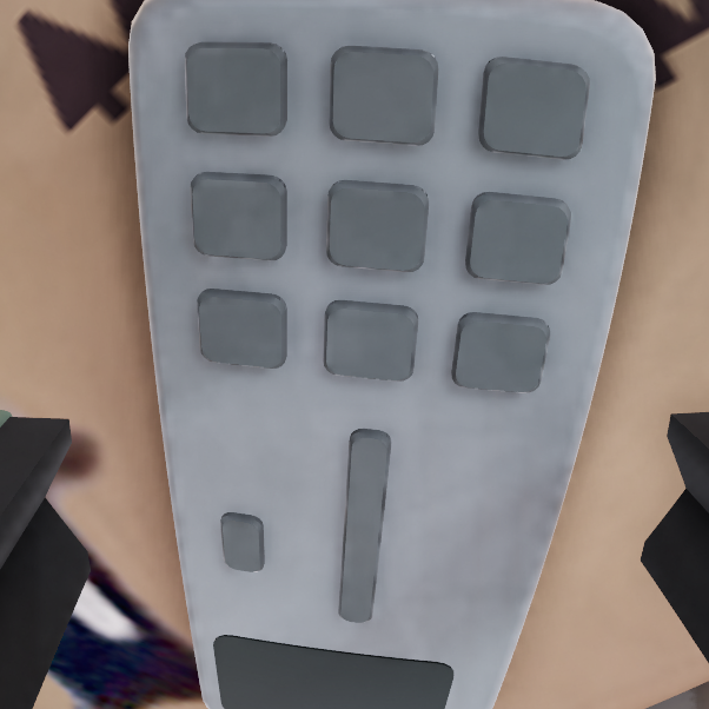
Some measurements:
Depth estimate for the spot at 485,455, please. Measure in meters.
0.105 m

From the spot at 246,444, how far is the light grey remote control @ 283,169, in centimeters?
4.3 cm

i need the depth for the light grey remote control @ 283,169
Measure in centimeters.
8.6 cm

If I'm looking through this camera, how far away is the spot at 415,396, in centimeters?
10.1 cm

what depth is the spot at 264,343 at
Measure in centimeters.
9.7 cm

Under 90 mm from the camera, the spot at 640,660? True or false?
False

